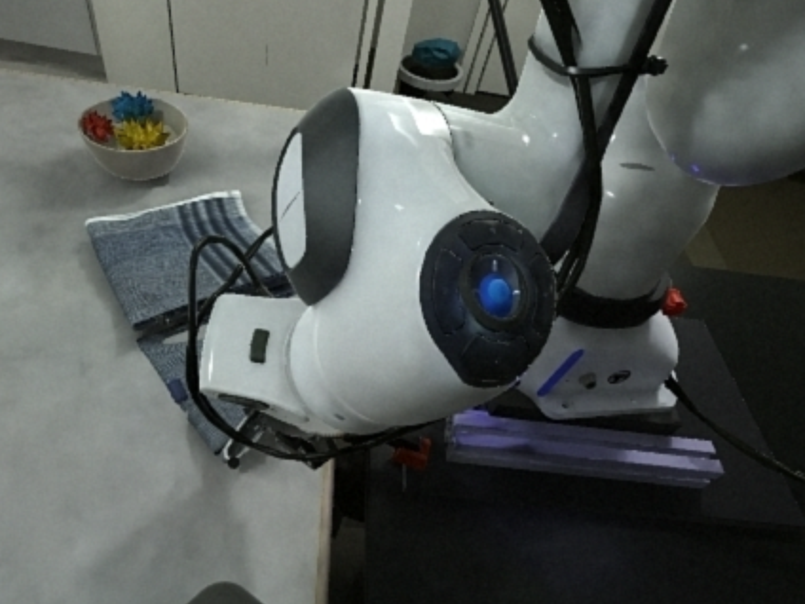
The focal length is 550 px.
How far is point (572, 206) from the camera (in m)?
0.299
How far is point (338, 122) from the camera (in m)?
0.257
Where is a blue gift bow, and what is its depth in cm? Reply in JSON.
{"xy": [126, 111], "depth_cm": 80.2}
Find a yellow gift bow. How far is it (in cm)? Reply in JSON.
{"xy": [149, 130], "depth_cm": 76.4}
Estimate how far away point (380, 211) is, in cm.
23.8
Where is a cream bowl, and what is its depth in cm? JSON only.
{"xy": [141, 168], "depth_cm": 77.0}
